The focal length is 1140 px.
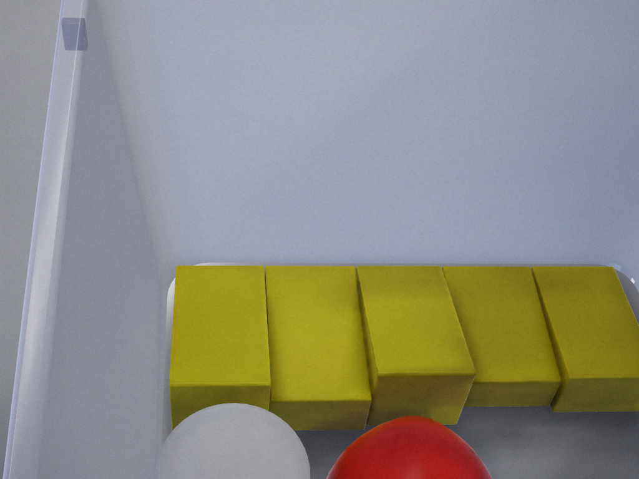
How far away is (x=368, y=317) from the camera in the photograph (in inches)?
13.02

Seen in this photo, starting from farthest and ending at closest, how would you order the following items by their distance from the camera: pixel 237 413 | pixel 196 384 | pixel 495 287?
pixel 495 287 > pixel 196 384 > pixel 237 413

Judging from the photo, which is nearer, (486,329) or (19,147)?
(486,329)

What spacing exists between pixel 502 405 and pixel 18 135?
0.605 feet

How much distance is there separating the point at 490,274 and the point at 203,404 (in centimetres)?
10.2

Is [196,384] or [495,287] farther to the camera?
[495,287]

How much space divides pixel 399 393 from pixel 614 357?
2.56 inches

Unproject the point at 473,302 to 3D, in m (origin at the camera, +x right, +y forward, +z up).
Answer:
(0.047, 0.348, -0.019)

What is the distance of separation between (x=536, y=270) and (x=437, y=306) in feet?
0.14

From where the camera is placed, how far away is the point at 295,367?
0.32 m

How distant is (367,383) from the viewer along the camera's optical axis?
320 mm

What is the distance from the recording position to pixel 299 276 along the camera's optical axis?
35.1cm

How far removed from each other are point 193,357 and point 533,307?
0.348 ft

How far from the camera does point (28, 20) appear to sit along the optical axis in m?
0.42

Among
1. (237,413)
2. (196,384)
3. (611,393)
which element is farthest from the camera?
(611,393)

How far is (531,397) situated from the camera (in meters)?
0.34

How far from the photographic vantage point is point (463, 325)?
1.118ft

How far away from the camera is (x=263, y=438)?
0.27 m

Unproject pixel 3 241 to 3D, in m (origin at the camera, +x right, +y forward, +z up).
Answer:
(-0.100, 0.363, -0.001)

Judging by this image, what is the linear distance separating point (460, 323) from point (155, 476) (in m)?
0.12

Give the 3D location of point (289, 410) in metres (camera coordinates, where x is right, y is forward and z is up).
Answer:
(-0.008, 0.319, -0.048)

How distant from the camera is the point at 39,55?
0.41m

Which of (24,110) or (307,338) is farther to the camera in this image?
(24,110)
